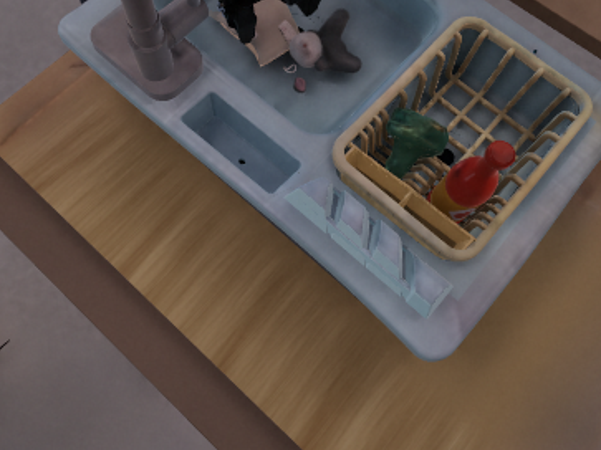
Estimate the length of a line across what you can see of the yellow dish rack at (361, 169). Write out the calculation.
Actual size ~ 12.9 cm
Edges: (395, 80), (529, 190)
Size in pixels = sqrt((529 - 395)**2 + (190 - 80)**2) = 173 px
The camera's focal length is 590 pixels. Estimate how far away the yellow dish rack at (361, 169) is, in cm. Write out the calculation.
Depth = focal length * actual size / size in pixels = 590 * 12.9 / 173 = 44.0 cm
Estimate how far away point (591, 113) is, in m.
0.469
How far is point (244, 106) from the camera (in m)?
0.458
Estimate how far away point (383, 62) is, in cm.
54.2
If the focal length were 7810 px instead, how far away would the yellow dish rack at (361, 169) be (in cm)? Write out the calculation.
Depth = focal length * actual size / size in pixels = 7810 * 12.9 / 173 = 582.4 cm
